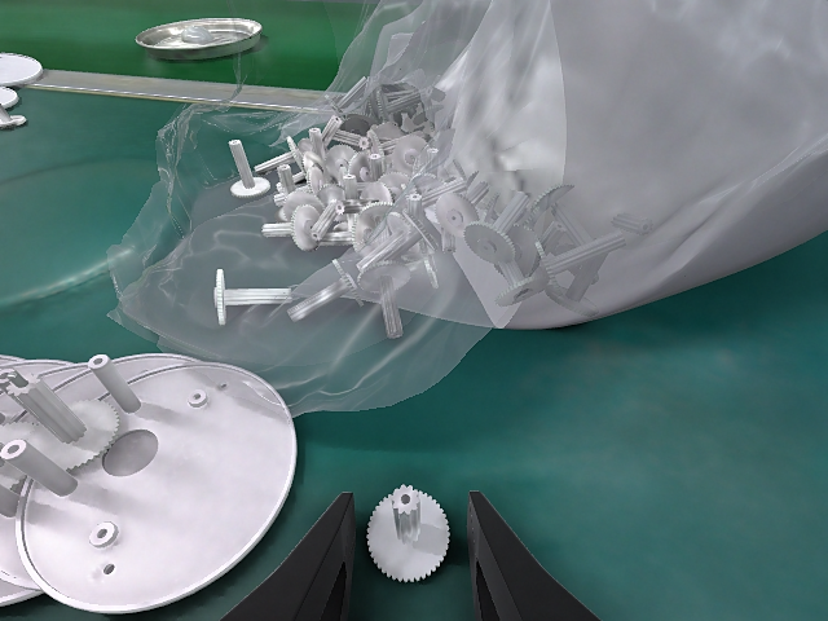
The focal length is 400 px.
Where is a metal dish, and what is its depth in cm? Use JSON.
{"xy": [196, 39], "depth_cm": 44.8}
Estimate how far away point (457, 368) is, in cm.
13.9
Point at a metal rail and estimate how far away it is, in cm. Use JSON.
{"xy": [144, 86], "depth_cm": 34.0}
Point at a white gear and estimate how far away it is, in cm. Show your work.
Position in the image: (415, 528)
Endpoints: (379, 505), (439, 566)
Size in pixels = sqrt((439 - 379)**2 + (566 - 505)**2) = 86 px
True size ~ 2.0 cm
Distance = focal length * true size / size in pixels = 400 * 2.0 / 86 = 9.3 cm
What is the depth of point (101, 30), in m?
0.51
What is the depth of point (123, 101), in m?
0.32
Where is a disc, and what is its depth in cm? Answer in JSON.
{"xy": [16, 66], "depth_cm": 35.7}
